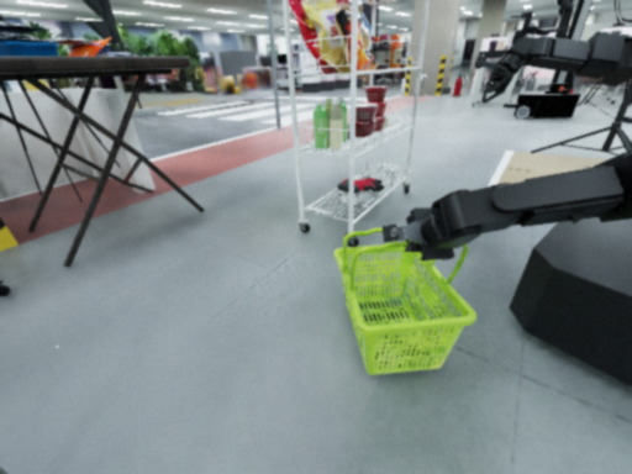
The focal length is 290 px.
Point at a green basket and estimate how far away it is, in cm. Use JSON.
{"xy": [415, 336], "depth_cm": 61.4}
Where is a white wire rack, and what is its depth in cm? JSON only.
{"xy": [289, 48], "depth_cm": 98.4}
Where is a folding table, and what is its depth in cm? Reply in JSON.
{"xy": [94, 66], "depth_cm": 99.6}
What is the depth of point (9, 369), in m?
0.769
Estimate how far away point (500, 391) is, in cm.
66.7
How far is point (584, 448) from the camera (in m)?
0.564
